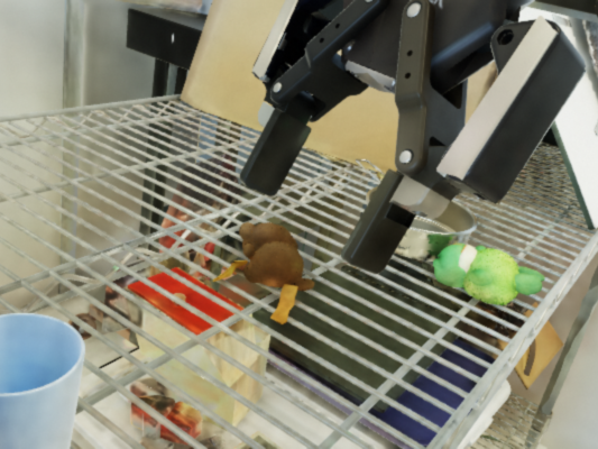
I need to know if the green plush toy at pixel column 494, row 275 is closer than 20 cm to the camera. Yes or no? No
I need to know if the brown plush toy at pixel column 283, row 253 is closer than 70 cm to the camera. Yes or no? Yes
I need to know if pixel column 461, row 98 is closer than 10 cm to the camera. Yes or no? No
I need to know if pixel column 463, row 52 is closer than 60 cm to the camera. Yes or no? Yes
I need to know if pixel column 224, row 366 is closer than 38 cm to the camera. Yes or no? No
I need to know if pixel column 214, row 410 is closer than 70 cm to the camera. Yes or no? No
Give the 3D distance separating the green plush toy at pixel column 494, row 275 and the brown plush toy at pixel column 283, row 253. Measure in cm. 15.8
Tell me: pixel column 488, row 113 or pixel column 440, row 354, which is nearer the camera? pixel column 488, row 113
